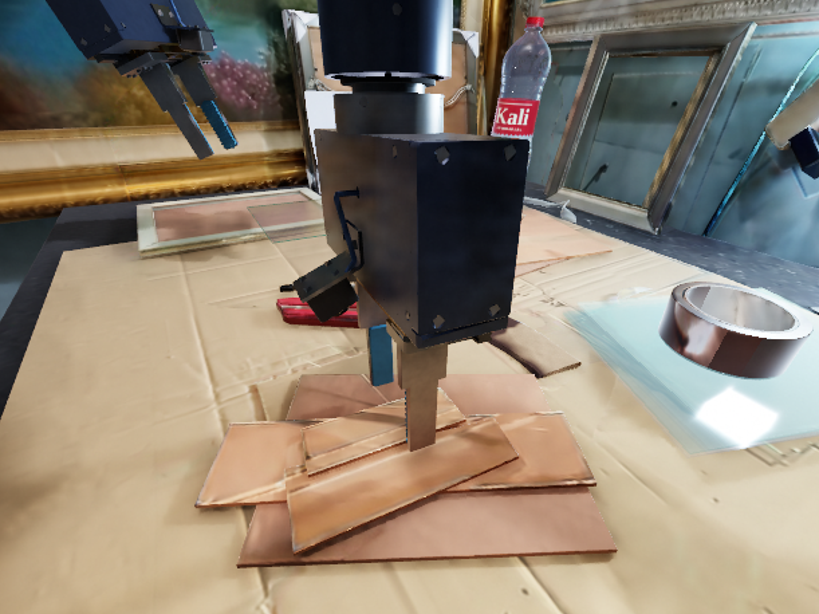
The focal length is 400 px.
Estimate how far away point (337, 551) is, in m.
0.209
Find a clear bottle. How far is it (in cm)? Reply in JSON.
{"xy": [516, 70], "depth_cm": 73.9}
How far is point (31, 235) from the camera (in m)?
0.744
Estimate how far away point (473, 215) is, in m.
0.138
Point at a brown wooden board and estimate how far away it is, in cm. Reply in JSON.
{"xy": [245, 445], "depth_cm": 26.0}
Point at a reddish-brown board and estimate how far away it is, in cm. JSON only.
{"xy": [412, 531], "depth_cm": 21.9}
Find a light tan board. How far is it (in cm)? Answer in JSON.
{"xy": [363, 433], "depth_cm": 26.5}
